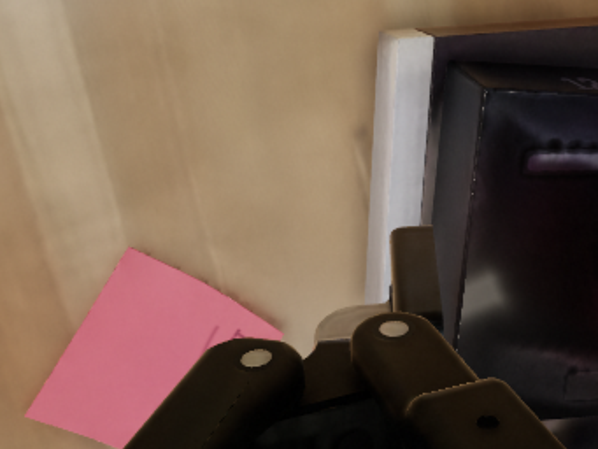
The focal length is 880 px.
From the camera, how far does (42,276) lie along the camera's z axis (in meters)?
0.316

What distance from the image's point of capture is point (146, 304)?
32.7 cm

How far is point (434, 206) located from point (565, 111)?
60 mm

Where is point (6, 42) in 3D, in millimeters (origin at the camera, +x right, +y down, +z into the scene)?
(-91, -57, 284)

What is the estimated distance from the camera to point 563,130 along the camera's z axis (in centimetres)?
29.1

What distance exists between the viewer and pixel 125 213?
1.032 ft

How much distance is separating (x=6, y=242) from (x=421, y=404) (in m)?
0.241

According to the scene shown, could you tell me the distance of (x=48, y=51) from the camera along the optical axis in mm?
288

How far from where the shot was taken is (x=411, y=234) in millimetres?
155

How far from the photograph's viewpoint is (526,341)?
1.054 ft

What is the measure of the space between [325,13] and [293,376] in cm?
21.4

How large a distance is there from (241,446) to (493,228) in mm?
210

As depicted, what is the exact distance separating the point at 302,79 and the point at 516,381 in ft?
0.452

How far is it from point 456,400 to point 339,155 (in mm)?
236

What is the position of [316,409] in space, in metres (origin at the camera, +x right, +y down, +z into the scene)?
(0.002, 0.024, 0.114)

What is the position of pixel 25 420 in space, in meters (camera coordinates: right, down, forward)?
(-0.099, 0.071, 0.335)

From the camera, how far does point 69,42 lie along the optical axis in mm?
288

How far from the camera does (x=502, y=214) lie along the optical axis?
0.978ft
